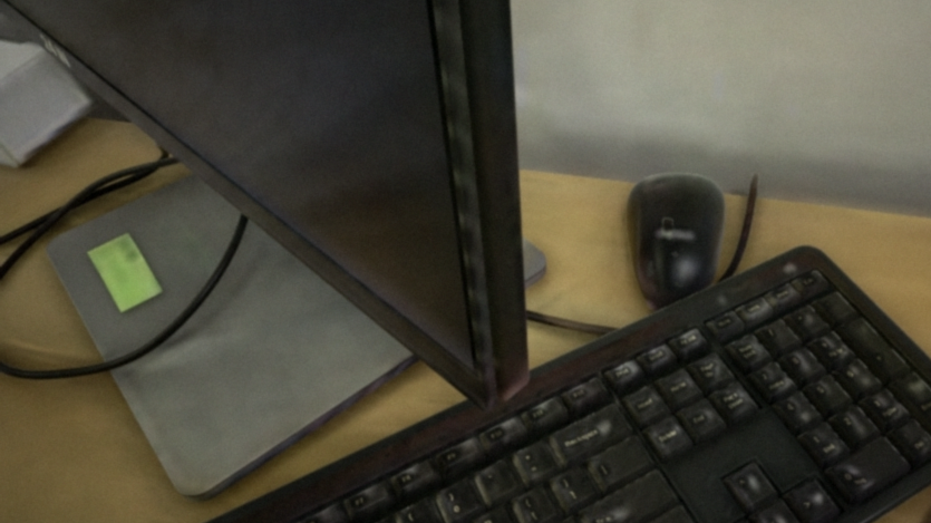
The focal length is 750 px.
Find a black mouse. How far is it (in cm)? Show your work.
Location: (682, 232)
Edges: (628, 242), (722, 242)
Span in the image = 722 - 628 = 94 px
Physical span: about 5.6 cm
Depth = focal length * physical span / span in the image = 750 * 5.6 / 94 = 44.7 cm
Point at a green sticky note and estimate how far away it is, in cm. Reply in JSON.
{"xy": [135, 272], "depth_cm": 45.5}
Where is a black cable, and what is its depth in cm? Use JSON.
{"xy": [37, 375], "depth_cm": 39.0}
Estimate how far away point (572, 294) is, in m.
0.443
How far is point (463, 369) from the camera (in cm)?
18.4
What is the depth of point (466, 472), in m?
0.341
